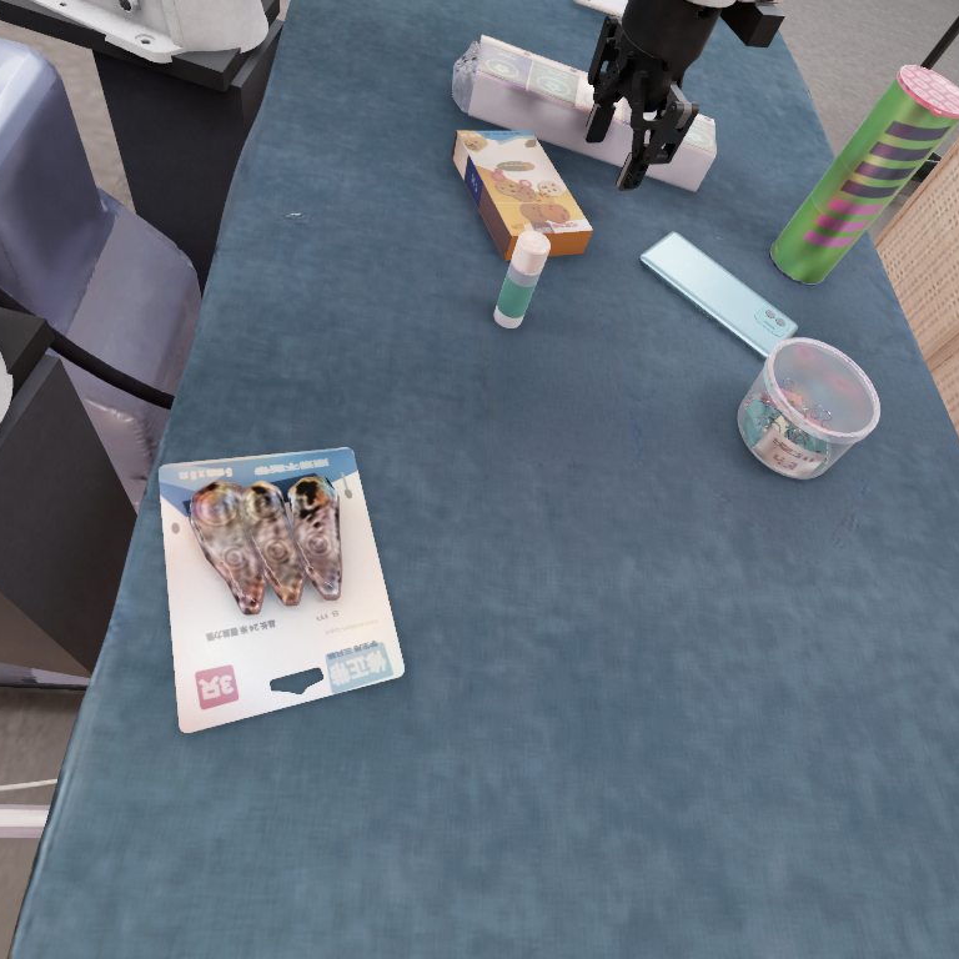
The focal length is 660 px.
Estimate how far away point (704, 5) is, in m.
0.51
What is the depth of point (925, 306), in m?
1.48
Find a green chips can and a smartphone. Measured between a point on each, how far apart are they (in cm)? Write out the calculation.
Green chips can: pixel (864, 189), depth ≈ 62.8 cm
Smartphone: pixel (754, 316), depth ≈ 66.2 cm
Offset in the image plane ≈ 14.6 cm
Depth offset = 66.2 - 62.8 = 3.4 cm
Straight-line distance = sqrt(offset in the image plane^2 + depth offset^2) = sqrt(14.6^2 + 3.4^2) = 15.0 cm
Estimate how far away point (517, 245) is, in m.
0.51
